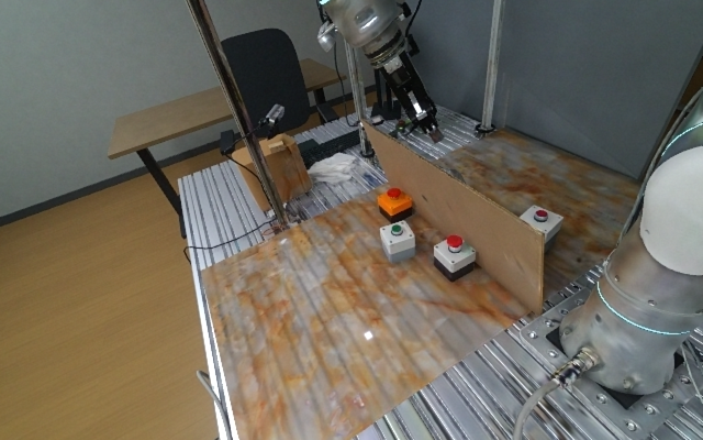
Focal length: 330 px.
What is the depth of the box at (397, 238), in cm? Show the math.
Actual size ≈ 9.9 cm
Endpoints: (393, 224), (404, 259)
Apparent size = √((404 - 393)² + (259 - 224)²) = 37 px
Distance = focal length · actual size / apparent size = 330 · 9.9 / 37 = 88.3 cm
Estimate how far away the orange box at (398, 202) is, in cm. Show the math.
Actual size ≈ 10.6 cm
Endpoints: (380, 212), (410, 197)
Apparent size = √((410 - 380)² + (212 - 197)²) = 34 px
Distance = focal length · actual size / apparent size = 330 · 10.6 / 34 = 102.9 cm
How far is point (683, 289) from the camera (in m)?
0.39
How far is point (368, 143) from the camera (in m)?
1.21
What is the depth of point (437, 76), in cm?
147.8
